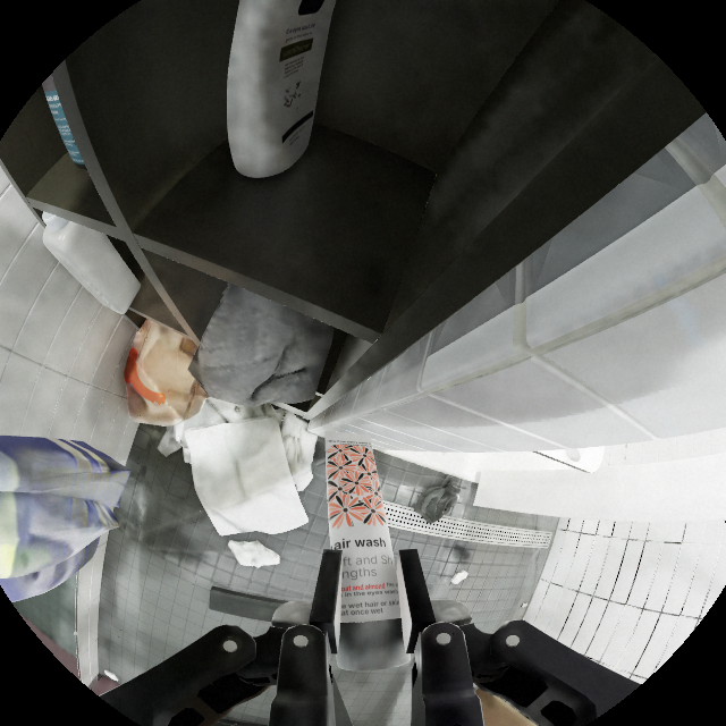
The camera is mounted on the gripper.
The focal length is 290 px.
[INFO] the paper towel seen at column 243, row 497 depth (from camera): 0.627 m.
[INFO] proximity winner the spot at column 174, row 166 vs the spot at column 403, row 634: The spot at column 403, row 634.
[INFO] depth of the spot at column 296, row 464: 0.710 m.
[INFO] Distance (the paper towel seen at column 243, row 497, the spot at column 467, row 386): 0.685 m.
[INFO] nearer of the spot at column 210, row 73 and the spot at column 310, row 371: The spot at column 210, row 73.
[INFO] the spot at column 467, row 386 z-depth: 0.126 m.
